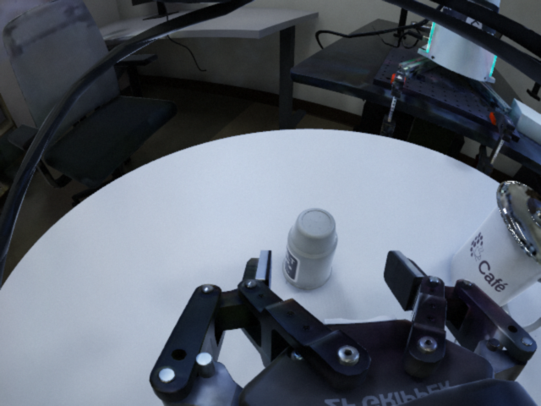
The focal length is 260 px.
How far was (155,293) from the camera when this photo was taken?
220 mm

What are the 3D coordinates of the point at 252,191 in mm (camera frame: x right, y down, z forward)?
(-21, -13, 303)

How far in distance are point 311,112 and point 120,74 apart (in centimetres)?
134.4

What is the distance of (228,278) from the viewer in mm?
232

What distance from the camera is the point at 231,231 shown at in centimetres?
26.7

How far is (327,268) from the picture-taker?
0.679 ft

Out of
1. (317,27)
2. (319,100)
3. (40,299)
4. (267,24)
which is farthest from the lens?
(319,100)

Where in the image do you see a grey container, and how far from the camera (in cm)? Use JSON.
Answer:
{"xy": [297, 263], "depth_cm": 19.8}

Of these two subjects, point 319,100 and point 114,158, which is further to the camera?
point 319,100

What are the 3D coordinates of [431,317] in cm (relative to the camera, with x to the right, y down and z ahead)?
(5.8, 4.1, 7.7)

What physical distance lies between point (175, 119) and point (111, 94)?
821 mm

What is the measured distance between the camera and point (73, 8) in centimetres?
64.7

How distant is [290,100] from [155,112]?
824mm

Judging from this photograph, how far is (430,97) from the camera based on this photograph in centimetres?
38.0

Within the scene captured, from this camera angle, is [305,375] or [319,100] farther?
[319,100]

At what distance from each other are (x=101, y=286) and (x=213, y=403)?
0.742 feet

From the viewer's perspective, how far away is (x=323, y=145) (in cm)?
36.0

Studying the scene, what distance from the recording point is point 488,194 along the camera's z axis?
0.296 meters
